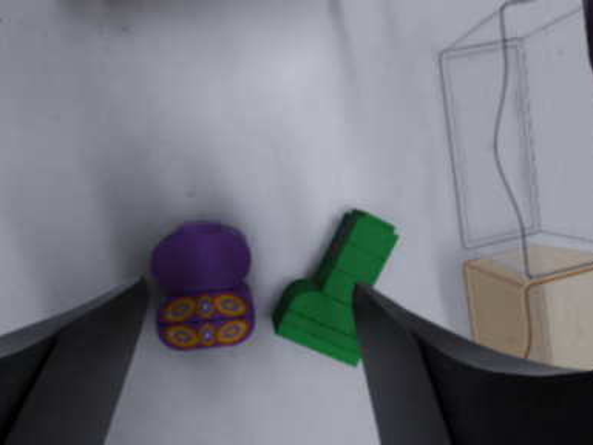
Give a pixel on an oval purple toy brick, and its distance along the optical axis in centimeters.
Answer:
(209, 263), 22.9 centimeters

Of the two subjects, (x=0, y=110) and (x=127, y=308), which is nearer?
(x=127, y=308)

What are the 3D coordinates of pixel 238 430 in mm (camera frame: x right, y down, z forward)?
(-46, 164, 282)

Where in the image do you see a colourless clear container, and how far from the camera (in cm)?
[555, 178], 27.7 cm

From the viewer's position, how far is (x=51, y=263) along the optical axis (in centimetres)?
24.3

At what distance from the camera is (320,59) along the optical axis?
0.257m

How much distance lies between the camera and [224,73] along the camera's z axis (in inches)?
9.73

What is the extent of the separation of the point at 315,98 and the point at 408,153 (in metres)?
0.082

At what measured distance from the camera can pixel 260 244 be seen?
10.48 inches

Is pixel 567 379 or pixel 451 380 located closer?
pixel 567 379

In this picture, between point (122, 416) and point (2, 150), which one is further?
point (122, 416)

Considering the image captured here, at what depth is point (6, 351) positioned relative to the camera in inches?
2.79

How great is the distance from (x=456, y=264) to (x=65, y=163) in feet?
0.983

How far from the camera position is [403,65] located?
0.268 meters

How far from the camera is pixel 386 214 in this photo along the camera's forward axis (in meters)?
0.280

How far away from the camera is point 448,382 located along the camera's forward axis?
0.079 m

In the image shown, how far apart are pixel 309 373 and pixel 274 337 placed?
0.042m

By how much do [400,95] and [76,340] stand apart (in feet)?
0.840

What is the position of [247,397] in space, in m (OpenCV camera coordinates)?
(-0.038, 0.137, 0.280)

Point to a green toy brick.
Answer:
(301, 300)
